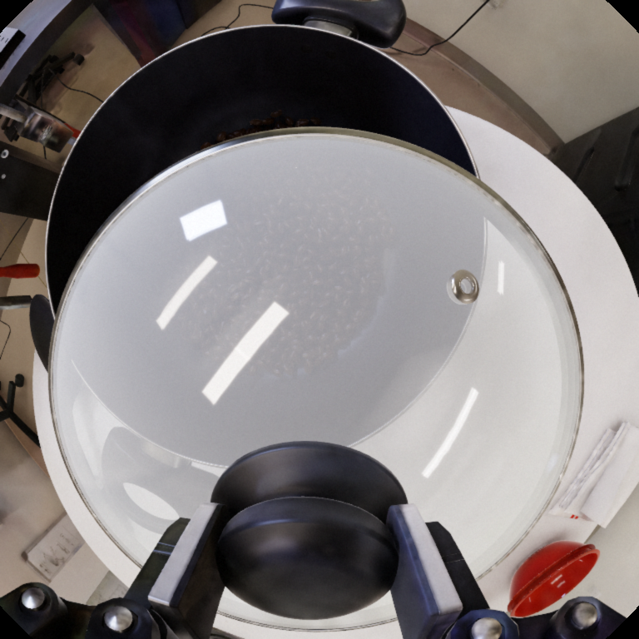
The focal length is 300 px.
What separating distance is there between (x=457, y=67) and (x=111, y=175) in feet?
4.57

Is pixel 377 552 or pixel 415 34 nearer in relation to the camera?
pixel 377 552

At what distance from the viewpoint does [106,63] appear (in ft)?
2.74

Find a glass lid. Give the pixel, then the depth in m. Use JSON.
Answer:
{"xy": [370, 309], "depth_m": 0.074}

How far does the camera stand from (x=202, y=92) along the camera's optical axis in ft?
0.51

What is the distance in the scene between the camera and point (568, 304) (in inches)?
3.44

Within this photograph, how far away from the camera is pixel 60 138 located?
14.5cm

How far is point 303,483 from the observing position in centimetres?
6.6

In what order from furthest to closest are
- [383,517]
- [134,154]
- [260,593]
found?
[134,154] > [383,517] > [260,593]

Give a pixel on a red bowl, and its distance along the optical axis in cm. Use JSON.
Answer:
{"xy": [545, 563], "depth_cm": 21.7}

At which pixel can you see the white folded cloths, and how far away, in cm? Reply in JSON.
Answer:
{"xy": [572, 504], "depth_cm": 23.3}

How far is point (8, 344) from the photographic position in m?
1.00

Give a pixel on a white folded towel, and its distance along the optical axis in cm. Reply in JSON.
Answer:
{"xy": [606, 491], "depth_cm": 21.2}

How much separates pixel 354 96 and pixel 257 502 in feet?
0.72

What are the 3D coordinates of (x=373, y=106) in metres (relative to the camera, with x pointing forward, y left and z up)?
(0.157, -0.036, 0.139)

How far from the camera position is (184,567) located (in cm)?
4.0

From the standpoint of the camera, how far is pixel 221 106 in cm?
17.9

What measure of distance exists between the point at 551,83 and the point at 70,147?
6.775ft

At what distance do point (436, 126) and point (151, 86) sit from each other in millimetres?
176

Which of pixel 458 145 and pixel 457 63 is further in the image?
pixel 457 63

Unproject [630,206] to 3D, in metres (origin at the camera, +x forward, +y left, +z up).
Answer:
(0.316, -0.611, 0.222)
